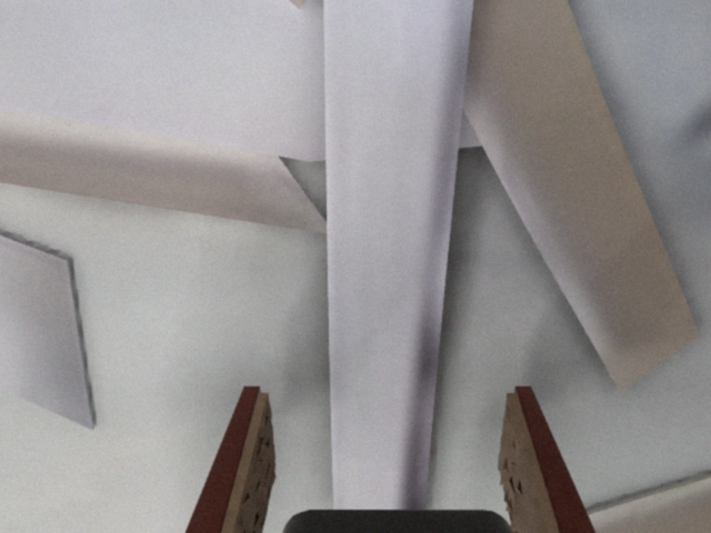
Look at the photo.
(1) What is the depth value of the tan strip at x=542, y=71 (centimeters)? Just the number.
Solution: 11.7
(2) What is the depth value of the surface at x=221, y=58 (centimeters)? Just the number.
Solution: 11.9
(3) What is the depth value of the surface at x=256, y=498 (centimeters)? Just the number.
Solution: 12.4
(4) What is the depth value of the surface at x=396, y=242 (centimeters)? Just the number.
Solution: 13.1
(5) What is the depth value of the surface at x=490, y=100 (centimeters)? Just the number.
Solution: 11.9
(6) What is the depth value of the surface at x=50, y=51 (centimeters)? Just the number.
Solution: 12.0
